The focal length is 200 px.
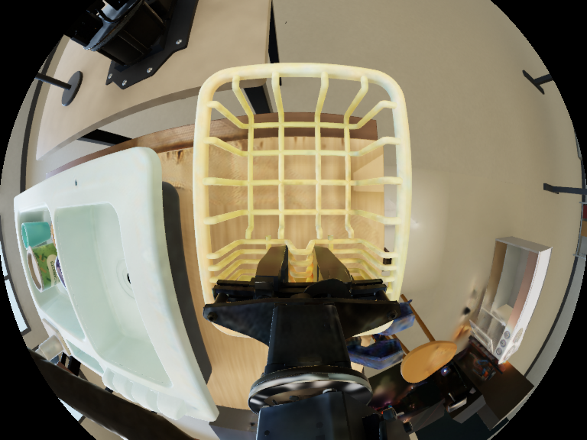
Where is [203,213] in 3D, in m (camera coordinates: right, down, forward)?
(-0.053, -0.004, 0.111)

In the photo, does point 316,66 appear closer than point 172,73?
Yes

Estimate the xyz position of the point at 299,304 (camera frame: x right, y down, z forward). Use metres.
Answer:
(0.003, 0.038, 0.086)

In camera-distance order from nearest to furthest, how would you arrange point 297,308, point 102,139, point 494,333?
point 297,308 < point 102,139 < point 494,333

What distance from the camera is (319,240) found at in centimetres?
15.3

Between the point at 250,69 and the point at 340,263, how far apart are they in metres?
0.132

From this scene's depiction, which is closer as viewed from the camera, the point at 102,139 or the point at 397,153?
the point at 397,153

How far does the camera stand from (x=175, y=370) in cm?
11.3

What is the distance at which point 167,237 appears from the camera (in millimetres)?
144

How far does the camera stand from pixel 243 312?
8.8 cm

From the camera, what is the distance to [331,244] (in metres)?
0.153

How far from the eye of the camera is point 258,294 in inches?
3.94

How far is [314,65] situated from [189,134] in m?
0.146

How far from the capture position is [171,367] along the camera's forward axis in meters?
0.113

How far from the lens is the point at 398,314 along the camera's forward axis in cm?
8.9

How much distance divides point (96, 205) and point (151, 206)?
5.58 inches

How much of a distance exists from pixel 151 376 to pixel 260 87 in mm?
433
